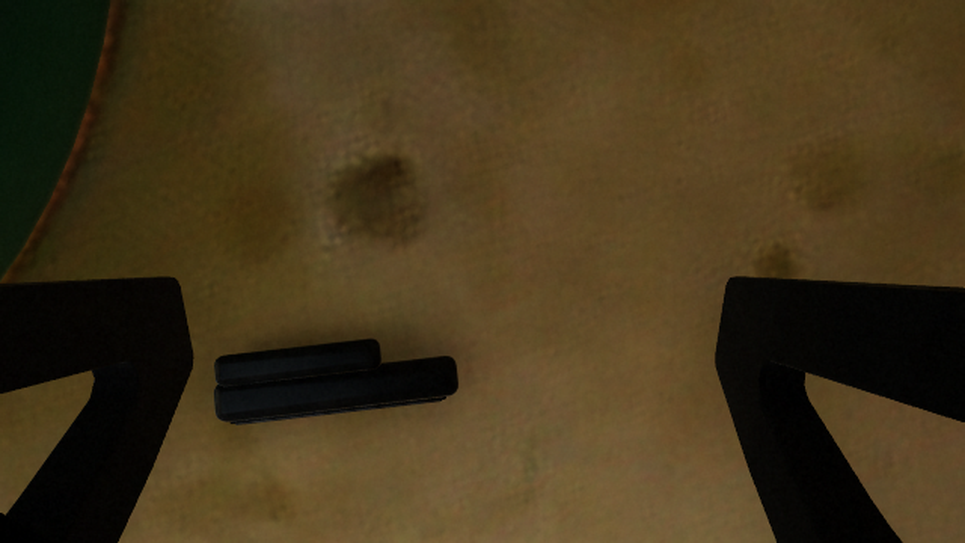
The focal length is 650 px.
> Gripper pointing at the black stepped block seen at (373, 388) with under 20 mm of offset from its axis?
no
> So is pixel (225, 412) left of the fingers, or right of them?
left
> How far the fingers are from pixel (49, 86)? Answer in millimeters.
86 mm
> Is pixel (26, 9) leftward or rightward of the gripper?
left
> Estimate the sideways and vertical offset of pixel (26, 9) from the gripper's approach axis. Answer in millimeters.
70 mm left and 42 mm up
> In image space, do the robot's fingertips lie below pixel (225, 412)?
no
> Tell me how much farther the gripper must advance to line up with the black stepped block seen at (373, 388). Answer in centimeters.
2.2 cm
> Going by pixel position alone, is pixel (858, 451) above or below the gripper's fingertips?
below
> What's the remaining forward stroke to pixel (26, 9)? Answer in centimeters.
2.9 cm
